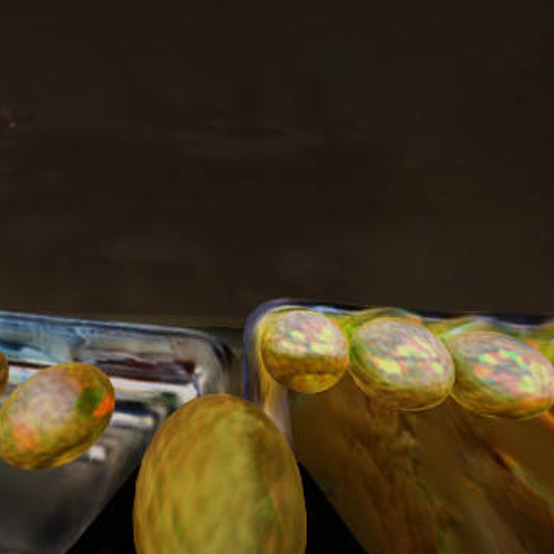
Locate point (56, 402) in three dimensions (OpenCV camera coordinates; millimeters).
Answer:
(-116, 66, 119)

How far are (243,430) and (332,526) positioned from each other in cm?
3.0

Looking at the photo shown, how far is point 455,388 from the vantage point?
19.5cm

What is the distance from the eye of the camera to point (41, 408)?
114 mm

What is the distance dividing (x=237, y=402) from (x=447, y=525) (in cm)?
14.6

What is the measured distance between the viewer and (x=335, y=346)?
0.569 ft

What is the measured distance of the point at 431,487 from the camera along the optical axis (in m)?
0.176

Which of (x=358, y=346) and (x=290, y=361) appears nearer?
(x=290, y=361)

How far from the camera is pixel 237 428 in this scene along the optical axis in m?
0.082

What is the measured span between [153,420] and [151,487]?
115 millimetres

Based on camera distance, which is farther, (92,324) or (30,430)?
(92,324)

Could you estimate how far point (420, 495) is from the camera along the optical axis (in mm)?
172

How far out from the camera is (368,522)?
157 mm

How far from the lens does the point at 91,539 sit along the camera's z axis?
2.34 inches

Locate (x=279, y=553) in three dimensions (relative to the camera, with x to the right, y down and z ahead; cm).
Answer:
(-0.2, 6.8, 7.1)

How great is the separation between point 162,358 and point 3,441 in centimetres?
8.6

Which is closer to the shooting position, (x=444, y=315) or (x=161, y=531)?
(x=161, y=531)
